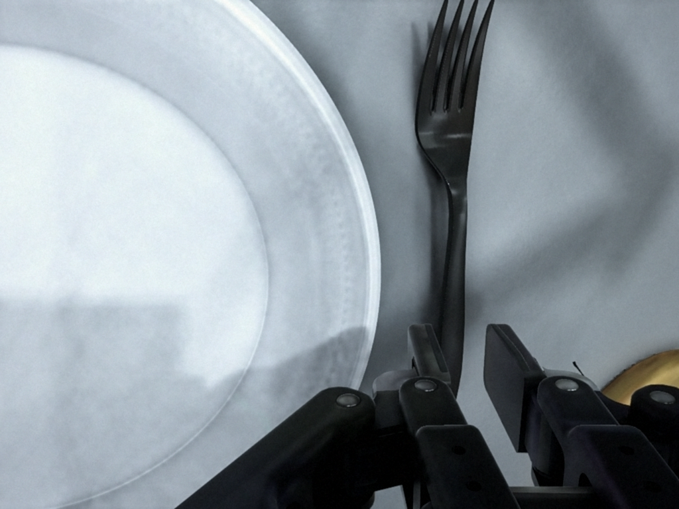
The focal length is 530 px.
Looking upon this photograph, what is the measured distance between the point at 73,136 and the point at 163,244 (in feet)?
0.143

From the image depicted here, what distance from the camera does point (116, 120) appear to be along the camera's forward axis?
16.6cm

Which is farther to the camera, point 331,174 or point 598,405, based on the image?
point 331,174

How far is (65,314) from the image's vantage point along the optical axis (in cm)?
17.5

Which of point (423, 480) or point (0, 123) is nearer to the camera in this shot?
point (423, 480)

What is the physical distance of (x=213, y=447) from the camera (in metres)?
0.202

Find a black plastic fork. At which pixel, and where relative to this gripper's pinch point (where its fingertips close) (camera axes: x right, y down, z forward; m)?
(450,159), offset (0.008, -0.070, 0.047)

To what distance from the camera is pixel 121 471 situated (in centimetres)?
19.6

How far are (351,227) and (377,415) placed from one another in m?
0.076

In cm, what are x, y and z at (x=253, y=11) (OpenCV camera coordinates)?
(-2.4, -6.9, 15.0)

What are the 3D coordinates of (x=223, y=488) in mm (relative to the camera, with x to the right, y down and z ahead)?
(-20, 40, 90)

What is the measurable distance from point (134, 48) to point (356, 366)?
12.7 cm

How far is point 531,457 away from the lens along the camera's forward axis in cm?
12.8

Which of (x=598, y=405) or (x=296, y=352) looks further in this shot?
(x=296, y=352)

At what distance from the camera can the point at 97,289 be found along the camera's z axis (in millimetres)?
177

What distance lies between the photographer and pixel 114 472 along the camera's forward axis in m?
0.195

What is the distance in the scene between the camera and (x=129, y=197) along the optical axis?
0.173 metres

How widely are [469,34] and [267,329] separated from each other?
13.5cm
